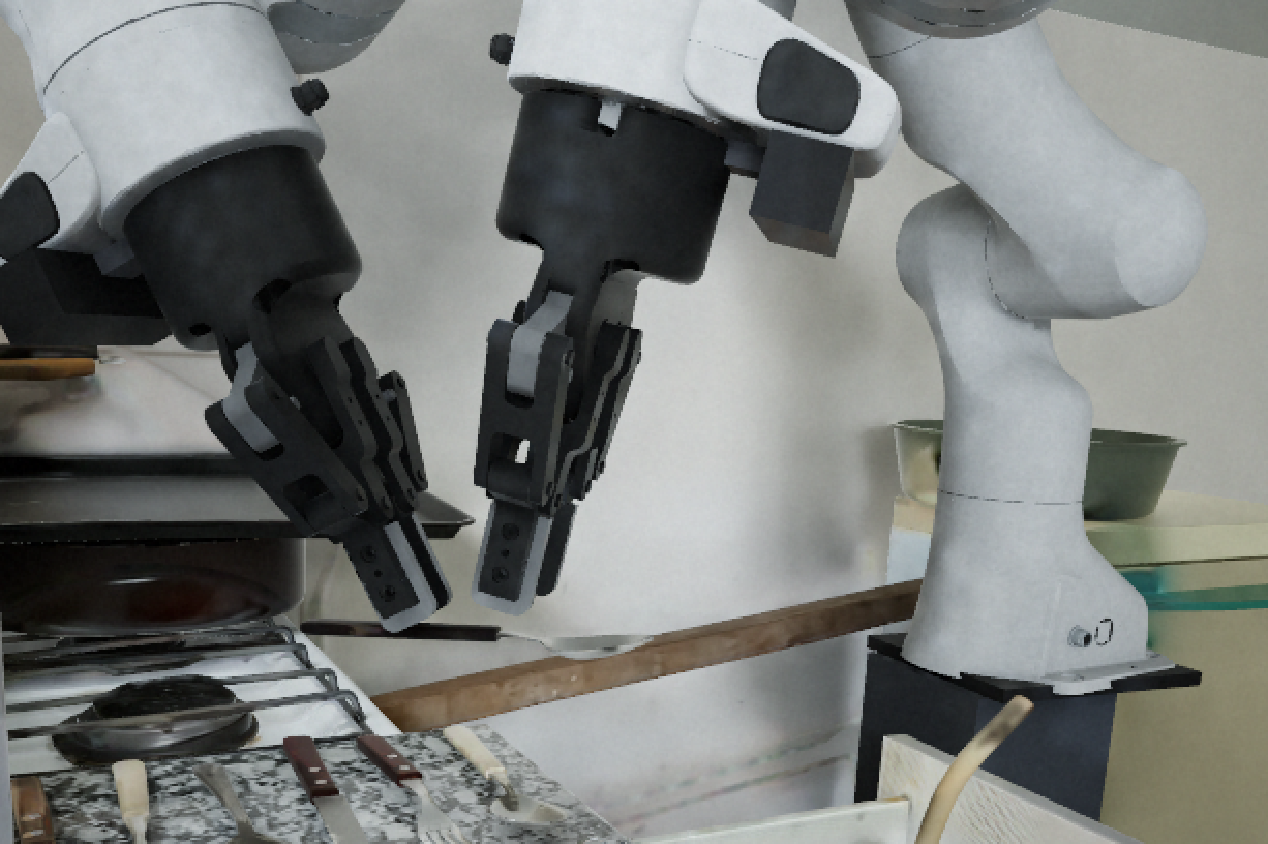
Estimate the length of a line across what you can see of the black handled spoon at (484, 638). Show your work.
Actual span: about 13.0 cm
Opposite edges: (300, 626), (632, 648)
Span in the image = sqrt((632 - 300)^2 + (648 - 626)^2) = 333 px
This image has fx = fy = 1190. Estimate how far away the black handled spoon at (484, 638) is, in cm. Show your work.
Depth = focal length * actual span / span in the image = 1190 * 13.0 / 333 = 46.5 cm
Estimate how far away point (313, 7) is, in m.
0.466
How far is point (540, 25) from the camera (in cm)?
37.5
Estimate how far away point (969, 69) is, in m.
0.803
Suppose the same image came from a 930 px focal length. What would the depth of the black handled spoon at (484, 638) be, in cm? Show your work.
Depth = focal length * actual span / span in the image = 930 * 13.0 / 333 = 36.3 cm
